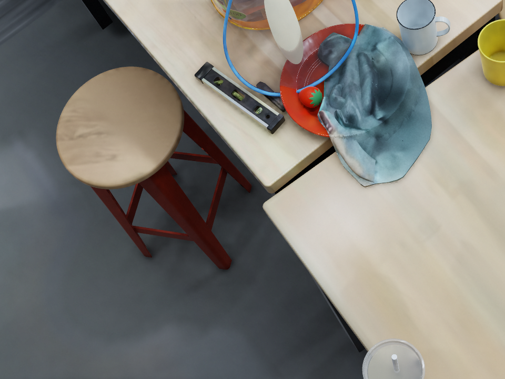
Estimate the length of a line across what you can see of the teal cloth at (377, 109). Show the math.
Physical size ≈ 24.7 cm
Opposite edges: (340, 161), (413, 60)
Size in pixels = √((413 - 340)² + (161 - 60)²) = 125 px
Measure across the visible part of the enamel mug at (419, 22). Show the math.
Physical size ≈ 9.1 cm
Opposite edges: (402, 40), (435, 8)
Size in pixels = √((435 - 402)² + (40 - 8)²) = 46 px
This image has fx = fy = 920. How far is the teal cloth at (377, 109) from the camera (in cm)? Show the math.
Depth = focal length · physical size / size in pixels = 920 · 24.7 / 125 = 181.8 cm
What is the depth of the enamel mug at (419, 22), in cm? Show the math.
Depth = focal length · physical size / size in pixels = 920 · 9.1 / 46 = 182.0 cm
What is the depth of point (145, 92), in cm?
237.5
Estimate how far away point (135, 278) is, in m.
2.92
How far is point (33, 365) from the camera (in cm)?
288.8
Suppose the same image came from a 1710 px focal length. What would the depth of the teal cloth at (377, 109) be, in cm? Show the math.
Depth = focal length · physical size / size in pixels = 1710 · 24.7 / 125 = 337.9 cm
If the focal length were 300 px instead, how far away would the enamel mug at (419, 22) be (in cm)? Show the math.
Depth = focal length · physical size / size in pixels = 300 · 9.1 / 46 = 59.3 cm
